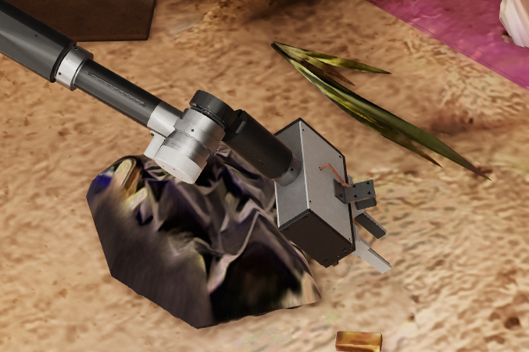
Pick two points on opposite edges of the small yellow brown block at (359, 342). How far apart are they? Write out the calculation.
Actual size ~ 5.4 cm
Endpoints: (335, 341), (381, 343)
Size in pixels = sqrt((381 - 335)**2 + (343 - 341)**2) = 46 px
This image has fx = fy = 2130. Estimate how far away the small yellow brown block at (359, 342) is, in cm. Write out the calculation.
Depth = focal length * actual size / size in pixels = 2130 * 5.4 / 46 = 250.0 cm
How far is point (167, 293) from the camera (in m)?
2.53
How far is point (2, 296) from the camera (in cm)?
259.4
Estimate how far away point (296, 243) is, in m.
2.34
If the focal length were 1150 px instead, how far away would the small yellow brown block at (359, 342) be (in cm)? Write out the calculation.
Depth = focal length * actual size / size in pixels = 1150 * 5.4 / 46 = 135.0 cm
